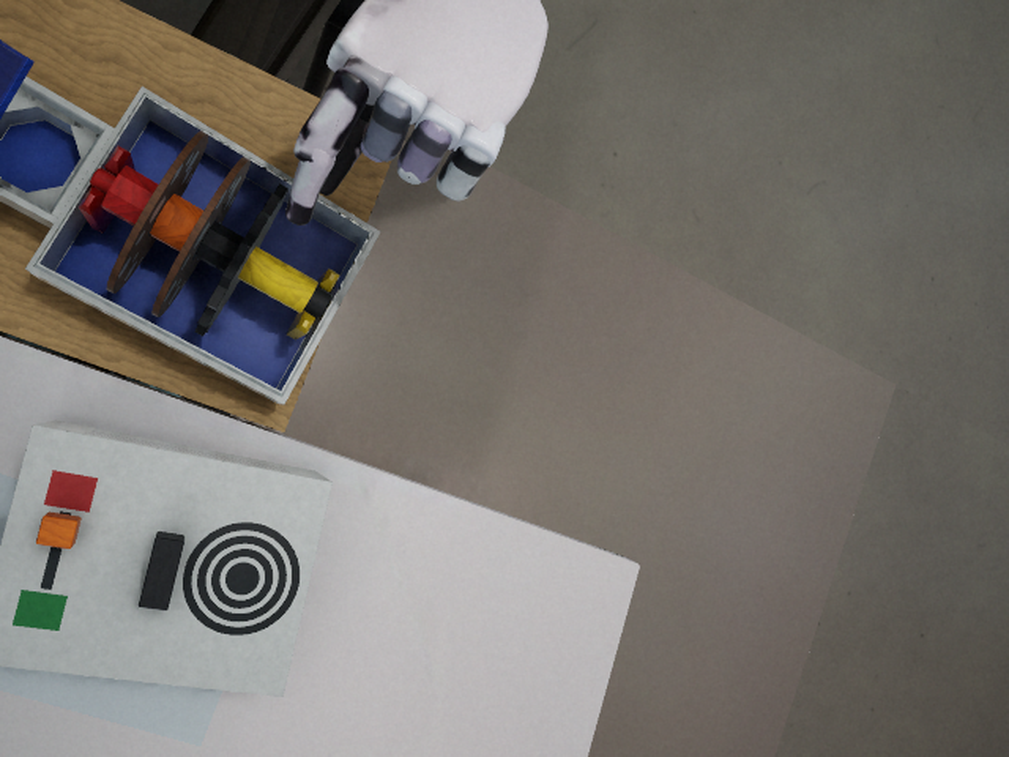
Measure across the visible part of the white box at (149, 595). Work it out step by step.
Physical size ≈ 13.8 cm
Edges: (133, 681), (179, 445)
Size in pixels = √((179 − 133)² + (681 − 445)²) = 240 px
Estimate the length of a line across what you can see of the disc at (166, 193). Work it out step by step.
Physical size ≈ 10.7 cm
Edges: (109, 291), (204, 132)
Size in pixels = √((204 − 109)² + (291 − 132)²) = 185 px
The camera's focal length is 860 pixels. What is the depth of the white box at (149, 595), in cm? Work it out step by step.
Distance = focal length × physical size / size in pixels = 860 × 13.8 / 240 = 49.5 cm
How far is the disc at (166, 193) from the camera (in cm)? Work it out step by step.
Distance = focal length × physical size / size in pixels = 860 × 10.7 / 185 = 49.7 cm
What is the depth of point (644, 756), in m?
1.546
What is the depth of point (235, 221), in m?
0.592
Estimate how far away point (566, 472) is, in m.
1.504
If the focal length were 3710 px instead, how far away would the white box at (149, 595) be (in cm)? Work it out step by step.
Distance = focal length × physical size / size in pixels = 3710 × 13.8 / 240 = 213.3 cm
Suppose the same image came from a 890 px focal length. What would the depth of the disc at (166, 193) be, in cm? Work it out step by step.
Distance = focal length × physical size / size in pixels = 890 × 10.7 / 185 = 51.5 cm
